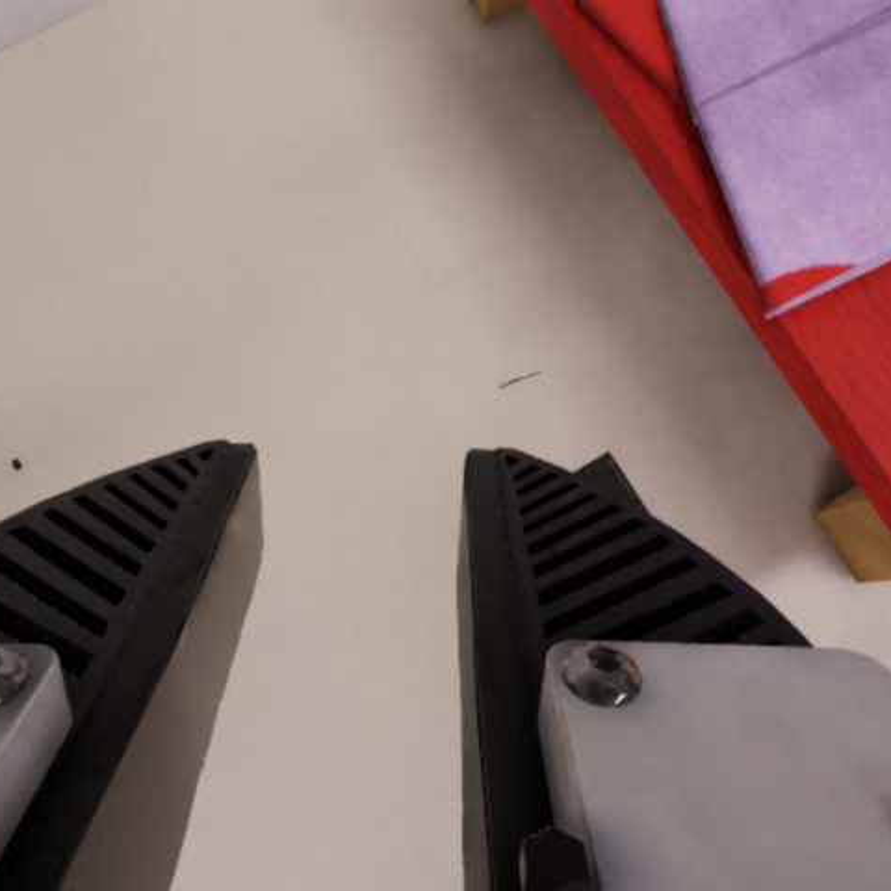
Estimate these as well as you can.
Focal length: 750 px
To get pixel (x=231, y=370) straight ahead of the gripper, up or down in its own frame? down
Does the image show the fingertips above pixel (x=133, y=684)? yes
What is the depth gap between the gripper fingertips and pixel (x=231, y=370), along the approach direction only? around 10.0 in
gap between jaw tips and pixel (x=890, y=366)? around 9.7 in
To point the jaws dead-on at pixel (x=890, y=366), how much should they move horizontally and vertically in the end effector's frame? right 7.2 in / down 1.4 in
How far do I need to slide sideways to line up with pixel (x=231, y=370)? left 3.8 in
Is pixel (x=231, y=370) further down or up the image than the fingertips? up
